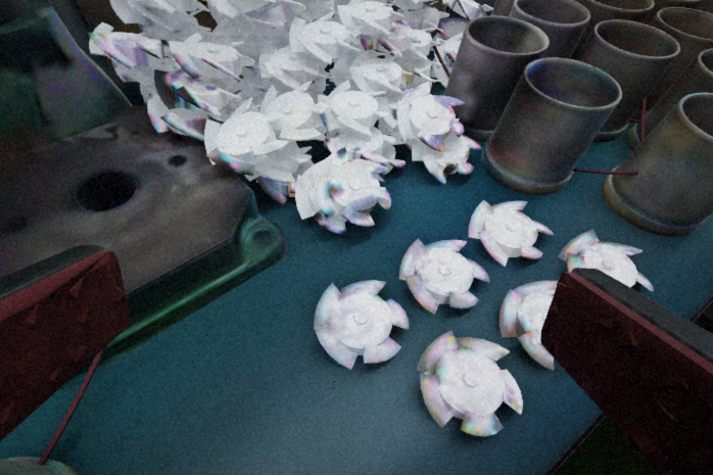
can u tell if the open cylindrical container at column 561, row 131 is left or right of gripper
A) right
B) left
A) right
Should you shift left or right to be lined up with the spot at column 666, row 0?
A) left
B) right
B) right
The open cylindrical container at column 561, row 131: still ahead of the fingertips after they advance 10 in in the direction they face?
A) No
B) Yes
A) No
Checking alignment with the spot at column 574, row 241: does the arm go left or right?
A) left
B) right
B) right
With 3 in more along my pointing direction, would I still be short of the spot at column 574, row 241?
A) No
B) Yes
B) Yes
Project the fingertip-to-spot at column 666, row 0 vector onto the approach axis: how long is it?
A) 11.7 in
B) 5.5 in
A) 11.7 in
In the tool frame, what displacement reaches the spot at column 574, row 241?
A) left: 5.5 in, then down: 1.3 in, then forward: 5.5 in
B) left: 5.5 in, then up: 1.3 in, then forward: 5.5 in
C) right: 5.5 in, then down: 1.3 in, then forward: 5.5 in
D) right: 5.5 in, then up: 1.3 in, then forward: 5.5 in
C) right: 5.5 in, then down: 1.3 in, then forward: 5.5 in
